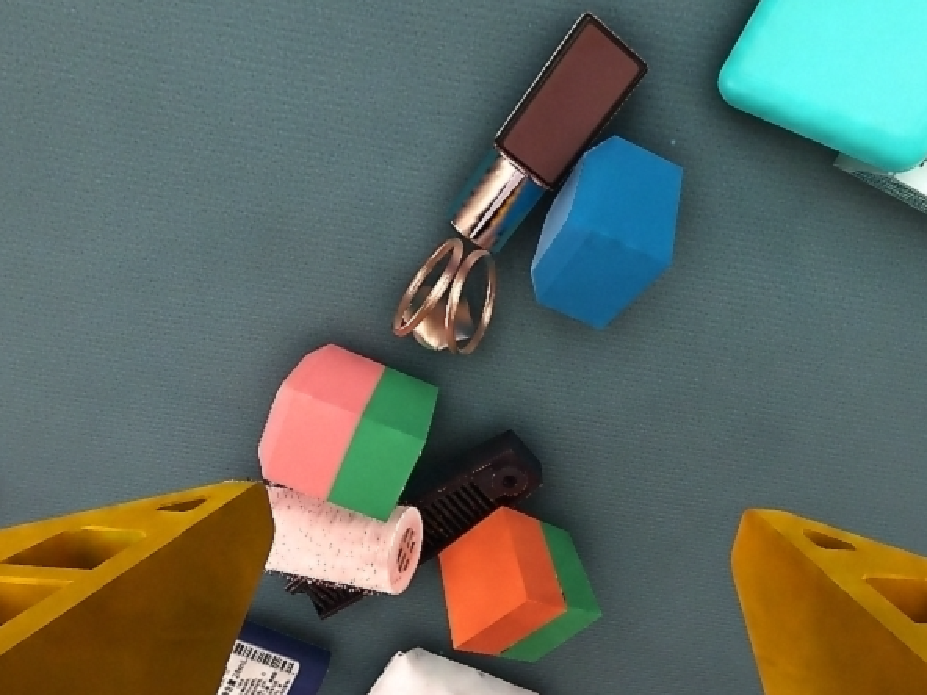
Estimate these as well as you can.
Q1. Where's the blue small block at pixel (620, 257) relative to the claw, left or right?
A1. Right

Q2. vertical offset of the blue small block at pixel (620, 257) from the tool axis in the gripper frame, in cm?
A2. Up 3.2 cm

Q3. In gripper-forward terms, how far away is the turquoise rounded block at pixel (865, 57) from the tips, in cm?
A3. 6.6 cm

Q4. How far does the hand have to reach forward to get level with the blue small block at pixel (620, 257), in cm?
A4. 4.7 cm

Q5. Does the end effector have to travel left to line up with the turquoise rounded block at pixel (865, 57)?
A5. Nope

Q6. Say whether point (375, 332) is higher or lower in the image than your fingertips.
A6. Higher

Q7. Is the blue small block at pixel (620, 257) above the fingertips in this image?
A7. Yep

